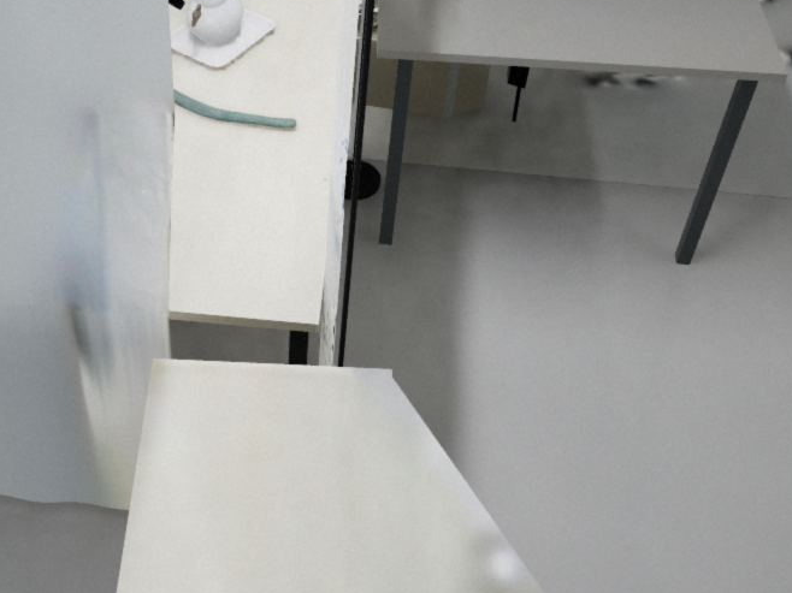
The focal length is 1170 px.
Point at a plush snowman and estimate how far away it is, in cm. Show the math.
Pixel: (212, 22)
Opposite edges: (192, 2), (243, 6)
Span in the image = √((243 - 192)² + (6 - 2)²) = 51 px
Actual span ≈ 13.4 cm
Distance = focal length · actual span / span in the image = 1170 · 13.4 / 51 = 307.4 cm
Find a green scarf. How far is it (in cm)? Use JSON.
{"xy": [219, 114], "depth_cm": 282.2}
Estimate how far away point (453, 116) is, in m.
4.063
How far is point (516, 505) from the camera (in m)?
2.941
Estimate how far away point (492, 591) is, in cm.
194.8
